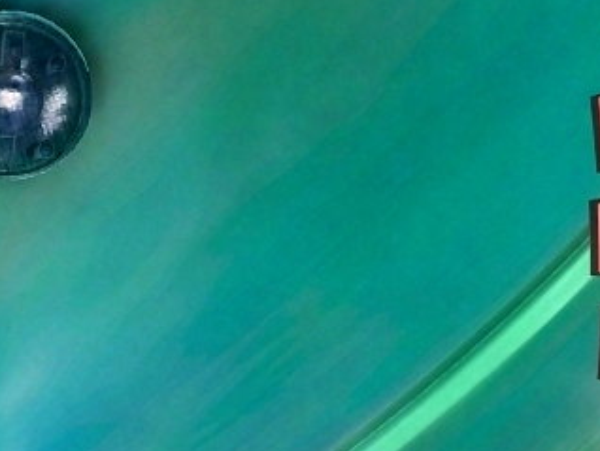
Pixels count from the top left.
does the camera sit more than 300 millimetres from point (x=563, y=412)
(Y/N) Y.
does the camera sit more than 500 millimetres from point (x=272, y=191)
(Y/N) N.
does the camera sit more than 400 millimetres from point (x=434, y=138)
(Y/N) N.
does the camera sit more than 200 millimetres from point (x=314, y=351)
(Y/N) Y.
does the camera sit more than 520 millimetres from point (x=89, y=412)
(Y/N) N.
